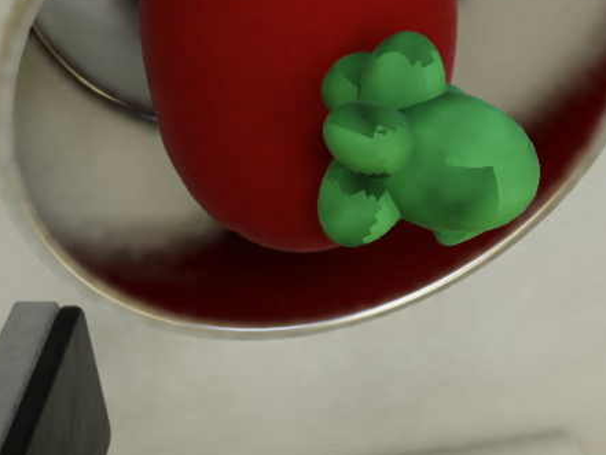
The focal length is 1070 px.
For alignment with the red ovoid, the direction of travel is left.
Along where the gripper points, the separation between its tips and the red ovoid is 106 mm.
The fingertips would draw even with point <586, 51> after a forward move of 144 mm.
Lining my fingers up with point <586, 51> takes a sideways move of 47 mm to the right.
